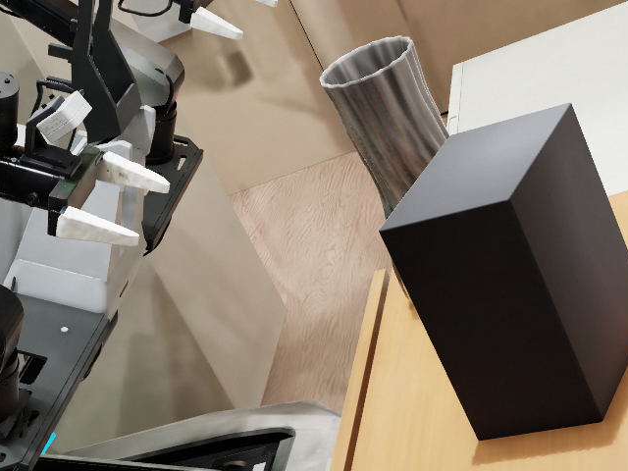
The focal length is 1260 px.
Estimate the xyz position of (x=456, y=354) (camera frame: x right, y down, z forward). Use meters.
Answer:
(0.102, 0.085, 0.902)

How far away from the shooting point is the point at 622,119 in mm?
1663

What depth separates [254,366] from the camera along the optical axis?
2619mm

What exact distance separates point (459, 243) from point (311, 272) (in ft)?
7.137

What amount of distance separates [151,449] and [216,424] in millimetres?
123

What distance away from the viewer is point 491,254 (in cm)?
84.8

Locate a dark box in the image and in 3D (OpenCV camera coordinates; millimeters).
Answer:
(490, 201), at (116, -22, 830)

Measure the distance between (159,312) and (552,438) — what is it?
1.543 m

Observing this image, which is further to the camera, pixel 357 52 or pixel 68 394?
pixel 68 394

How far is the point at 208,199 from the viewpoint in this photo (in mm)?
2671

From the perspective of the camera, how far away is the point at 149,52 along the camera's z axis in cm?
193.2

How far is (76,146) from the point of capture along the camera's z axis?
1.707 meters

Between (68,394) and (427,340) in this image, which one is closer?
(427,340)

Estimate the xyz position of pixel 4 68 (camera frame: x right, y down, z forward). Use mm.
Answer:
(-532, -288, 2171)

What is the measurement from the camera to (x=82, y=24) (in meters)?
1.513

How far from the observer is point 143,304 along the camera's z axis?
2373 millimetres

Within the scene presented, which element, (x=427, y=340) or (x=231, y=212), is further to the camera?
(x=231, y=212)

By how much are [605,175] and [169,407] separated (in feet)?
3.968
